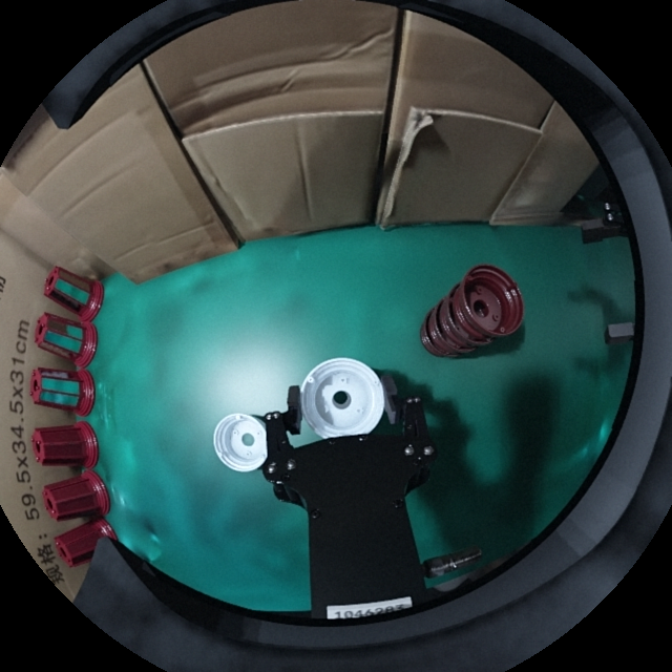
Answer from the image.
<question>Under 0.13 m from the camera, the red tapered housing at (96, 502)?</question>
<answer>no</answer>
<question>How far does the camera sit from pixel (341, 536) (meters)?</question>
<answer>0.084 m</answer>
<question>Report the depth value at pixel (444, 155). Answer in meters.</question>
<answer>0.204 m</answer>
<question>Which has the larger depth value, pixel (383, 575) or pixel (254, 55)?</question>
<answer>pixel (254, 55)</answer>
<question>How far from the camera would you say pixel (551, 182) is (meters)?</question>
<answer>0.244 m</answer>
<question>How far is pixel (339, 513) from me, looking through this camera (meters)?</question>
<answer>0.093 m</answer>
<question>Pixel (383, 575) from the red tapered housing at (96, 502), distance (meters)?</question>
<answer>0.418 m</answer>
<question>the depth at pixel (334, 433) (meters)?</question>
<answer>0.180 m</answer>
